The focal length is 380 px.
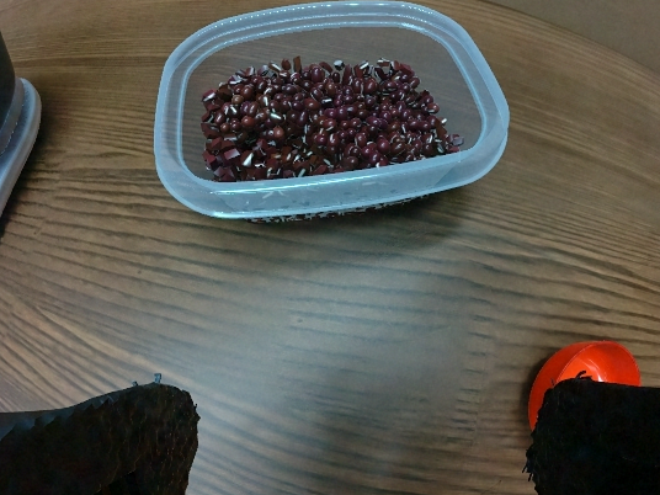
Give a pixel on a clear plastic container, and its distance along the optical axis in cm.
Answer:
(384, 30), 18.6 cm

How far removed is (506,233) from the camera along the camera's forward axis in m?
0.209

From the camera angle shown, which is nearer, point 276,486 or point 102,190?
point 276,486

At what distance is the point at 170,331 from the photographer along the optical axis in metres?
0.189

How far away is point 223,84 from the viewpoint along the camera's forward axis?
0.624 ft

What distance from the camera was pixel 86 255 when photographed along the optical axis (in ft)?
0.668

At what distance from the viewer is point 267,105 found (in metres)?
0.186

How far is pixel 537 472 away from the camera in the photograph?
66 millimetres

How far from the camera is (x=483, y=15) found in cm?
28.4

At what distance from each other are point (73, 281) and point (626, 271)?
14.16 inches

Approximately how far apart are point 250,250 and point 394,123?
10.4cm

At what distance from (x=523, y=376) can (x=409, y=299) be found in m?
0.079

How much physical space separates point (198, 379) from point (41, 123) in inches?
10.06

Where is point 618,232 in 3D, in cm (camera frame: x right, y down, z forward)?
(20.1, -0.8, 20.9)

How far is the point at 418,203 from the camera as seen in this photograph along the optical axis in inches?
8.47

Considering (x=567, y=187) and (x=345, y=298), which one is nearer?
(x=345, y=298)

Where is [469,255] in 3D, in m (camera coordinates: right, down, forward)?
(0.079, 0.005, 0.204)

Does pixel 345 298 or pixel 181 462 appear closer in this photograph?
pixel 181 462
